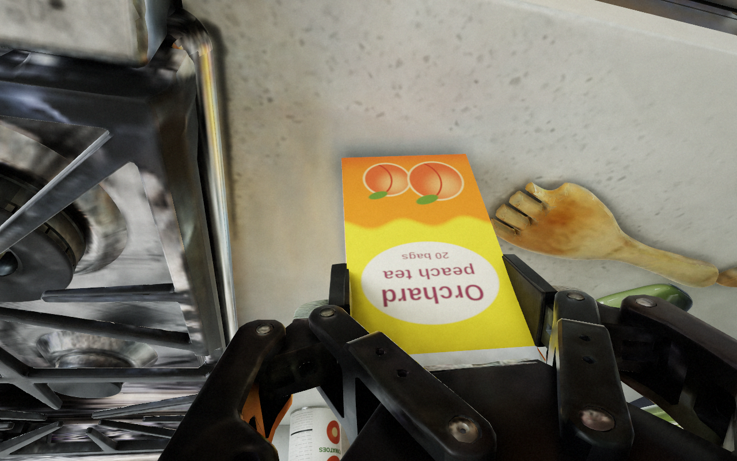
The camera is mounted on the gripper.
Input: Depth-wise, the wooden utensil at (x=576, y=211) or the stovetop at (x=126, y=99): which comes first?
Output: That would be the stovetop.
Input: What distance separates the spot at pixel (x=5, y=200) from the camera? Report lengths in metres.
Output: I'd estimate 0.209 m.
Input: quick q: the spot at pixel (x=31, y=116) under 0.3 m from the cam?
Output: Yes.
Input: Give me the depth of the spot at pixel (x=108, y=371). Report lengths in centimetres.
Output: 29.9 cm from the camera.
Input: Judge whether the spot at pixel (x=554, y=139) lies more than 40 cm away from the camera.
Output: No.
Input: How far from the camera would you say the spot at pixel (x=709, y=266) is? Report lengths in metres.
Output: I'd estimate 0.314 m.
